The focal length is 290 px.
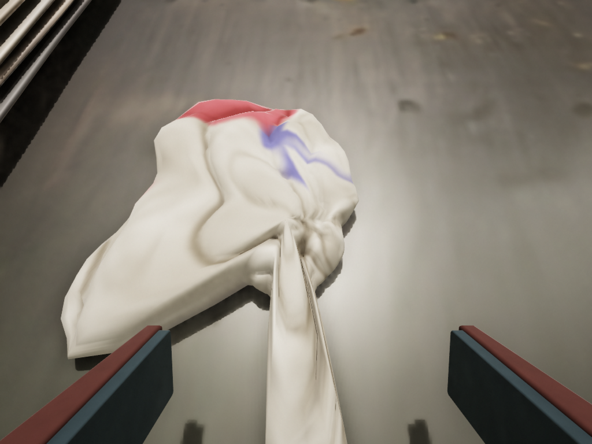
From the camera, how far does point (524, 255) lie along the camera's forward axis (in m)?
0.15

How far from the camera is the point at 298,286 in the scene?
0.12 m

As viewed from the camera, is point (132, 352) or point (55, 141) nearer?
point (132, 352)

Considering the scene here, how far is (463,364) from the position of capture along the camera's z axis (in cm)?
7.6

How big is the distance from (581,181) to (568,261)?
0.06 metres

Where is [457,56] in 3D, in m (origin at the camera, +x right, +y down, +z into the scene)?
(0.131, -0.134, 0.239)

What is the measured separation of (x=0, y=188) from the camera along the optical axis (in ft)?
0.58

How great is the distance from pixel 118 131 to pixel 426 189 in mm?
205

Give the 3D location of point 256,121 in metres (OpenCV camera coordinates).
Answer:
(-0.023, -0.058, 0.169)

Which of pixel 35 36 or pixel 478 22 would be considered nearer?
pixel 35 36

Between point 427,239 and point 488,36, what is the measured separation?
0.21 metres

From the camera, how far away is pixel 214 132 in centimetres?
16.7

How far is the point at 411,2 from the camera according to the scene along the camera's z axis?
0.926 feet

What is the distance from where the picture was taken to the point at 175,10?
0.28 metres

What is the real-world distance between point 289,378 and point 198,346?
5.1cm

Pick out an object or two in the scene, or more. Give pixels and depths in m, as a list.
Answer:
- white cloth (275, 208): 0.133 m

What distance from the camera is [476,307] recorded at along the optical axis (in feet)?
0.46

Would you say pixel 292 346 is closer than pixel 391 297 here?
Yes
